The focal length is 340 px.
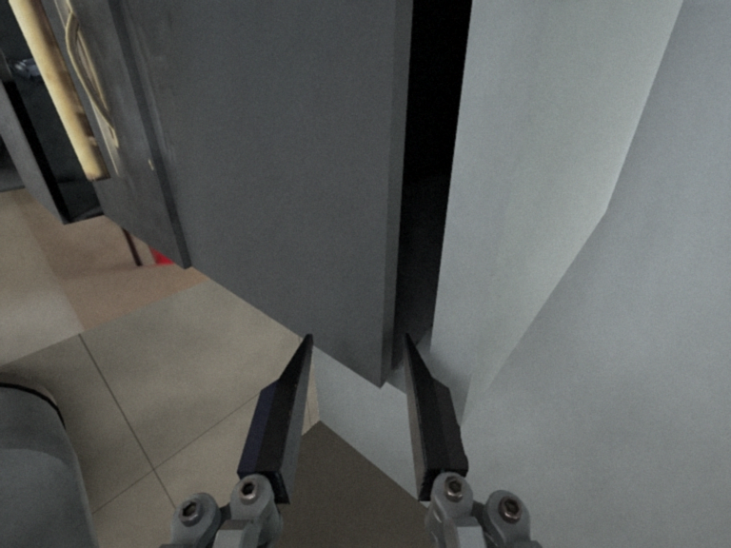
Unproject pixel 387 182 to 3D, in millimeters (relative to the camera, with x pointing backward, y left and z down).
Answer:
(-110, -7, -30)

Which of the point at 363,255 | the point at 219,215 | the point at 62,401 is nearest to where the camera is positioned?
the point at 363,255

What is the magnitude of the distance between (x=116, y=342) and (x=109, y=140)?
0.69 m

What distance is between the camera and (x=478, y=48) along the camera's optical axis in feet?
0.30

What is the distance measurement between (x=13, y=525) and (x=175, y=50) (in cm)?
73.2

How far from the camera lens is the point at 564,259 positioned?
0.25m

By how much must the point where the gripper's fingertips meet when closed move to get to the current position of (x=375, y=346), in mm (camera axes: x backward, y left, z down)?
(-2, -8, 5)

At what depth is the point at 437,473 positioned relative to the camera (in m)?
0.09

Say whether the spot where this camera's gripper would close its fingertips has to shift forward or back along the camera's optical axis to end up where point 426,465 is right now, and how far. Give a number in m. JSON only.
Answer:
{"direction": "back", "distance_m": 0.054}

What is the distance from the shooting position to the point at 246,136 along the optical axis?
152 mm

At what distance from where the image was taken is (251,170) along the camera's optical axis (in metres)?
0.16

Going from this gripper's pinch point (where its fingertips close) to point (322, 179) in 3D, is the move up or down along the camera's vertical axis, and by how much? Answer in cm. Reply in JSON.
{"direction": "up", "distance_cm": 6.4}

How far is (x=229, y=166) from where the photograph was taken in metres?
0.17

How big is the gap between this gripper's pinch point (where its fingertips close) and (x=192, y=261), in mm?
172

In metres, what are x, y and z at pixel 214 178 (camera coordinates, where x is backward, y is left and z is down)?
(-0.185, 0.083, -0.052)

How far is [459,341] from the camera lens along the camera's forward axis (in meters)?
0.14

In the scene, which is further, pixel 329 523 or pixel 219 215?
pixel 329 523

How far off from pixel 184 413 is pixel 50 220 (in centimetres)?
62.1

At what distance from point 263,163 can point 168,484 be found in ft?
4.06

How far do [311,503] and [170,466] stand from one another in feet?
1.75

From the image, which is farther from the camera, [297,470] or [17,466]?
[297,470]

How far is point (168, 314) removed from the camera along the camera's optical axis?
2.788 ft

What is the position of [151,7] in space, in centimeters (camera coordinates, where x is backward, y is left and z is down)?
(-16.3, 10.3, -12.9)

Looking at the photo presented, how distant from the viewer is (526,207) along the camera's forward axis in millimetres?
121

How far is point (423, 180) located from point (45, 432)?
0.71 metres

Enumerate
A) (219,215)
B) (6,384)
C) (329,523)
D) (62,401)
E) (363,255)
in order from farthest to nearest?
(329,523) → (62,401) → (6,384) → (219,215) → (363,255)

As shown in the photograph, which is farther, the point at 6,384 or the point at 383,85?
the point at 6,384
